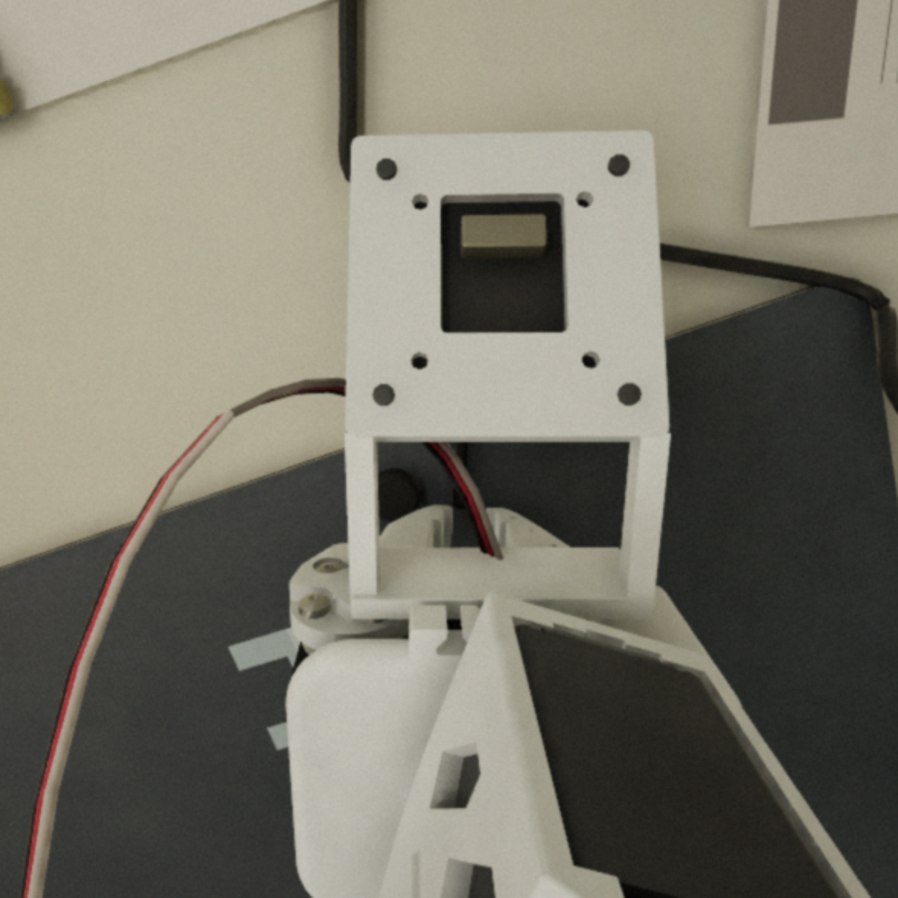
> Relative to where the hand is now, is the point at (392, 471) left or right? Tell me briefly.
left
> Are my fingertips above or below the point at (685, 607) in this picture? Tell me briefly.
In the picture, the fingertips are above the point at (685, 607).
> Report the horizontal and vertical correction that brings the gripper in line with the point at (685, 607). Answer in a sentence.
You'd go 8.2 centimetres right and 4.0 centimetres down.
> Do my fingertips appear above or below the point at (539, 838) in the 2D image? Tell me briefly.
The fingertips appear above the point at (539, 838) in the 2D image.
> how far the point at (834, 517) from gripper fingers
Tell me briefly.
approx 12.8 centimetres
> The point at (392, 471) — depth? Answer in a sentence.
It's about 19.8 centimetres away.
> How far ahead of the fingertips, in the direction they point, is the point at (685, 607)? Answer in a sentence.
The point at (685, 607) is 1.6 centimetres ahead.
